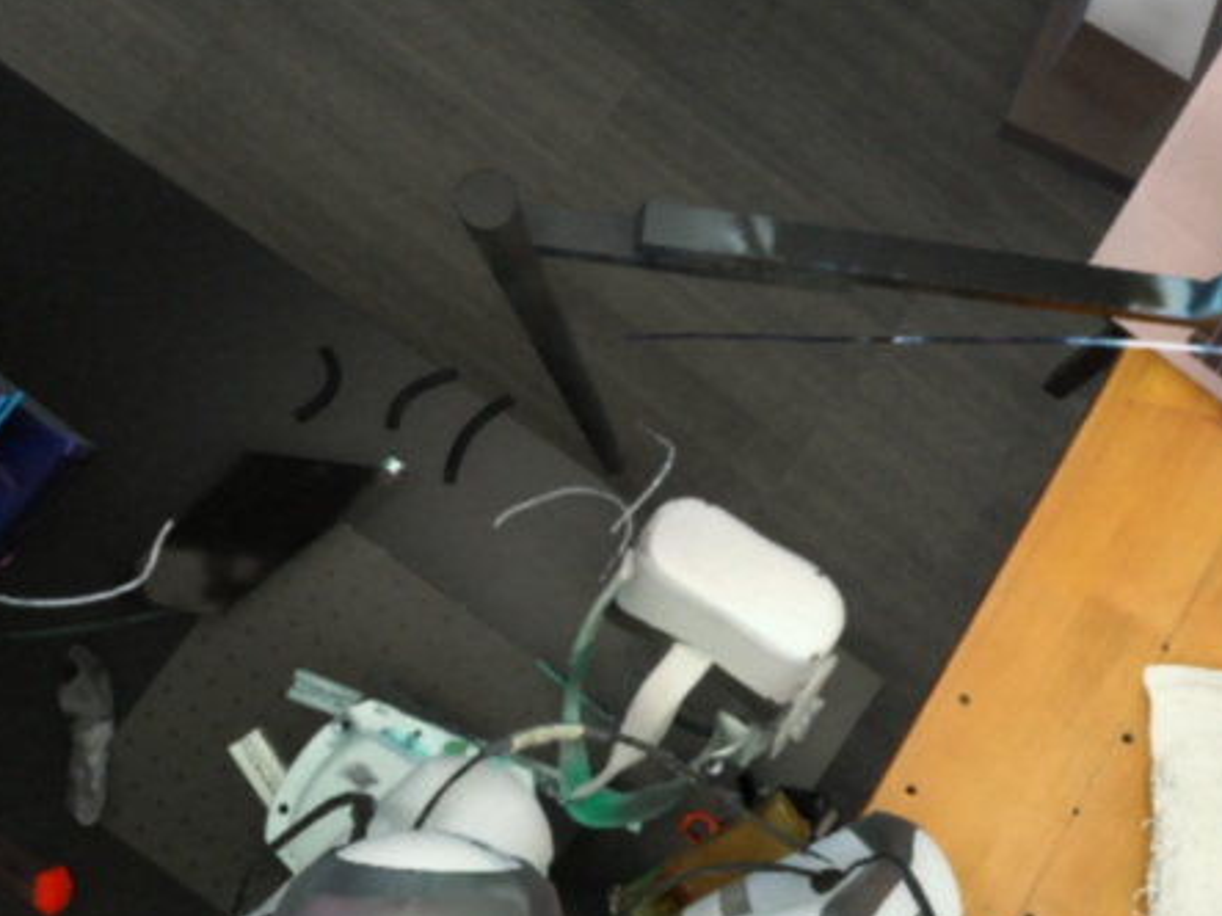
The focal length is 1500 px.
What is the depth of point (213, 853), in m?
1.23
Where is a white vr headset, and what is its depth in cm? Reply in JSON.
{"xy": [726, 622], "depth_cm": 107.0}
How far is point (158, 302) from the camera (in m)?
1.29
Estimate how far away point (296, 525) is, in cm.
124.0
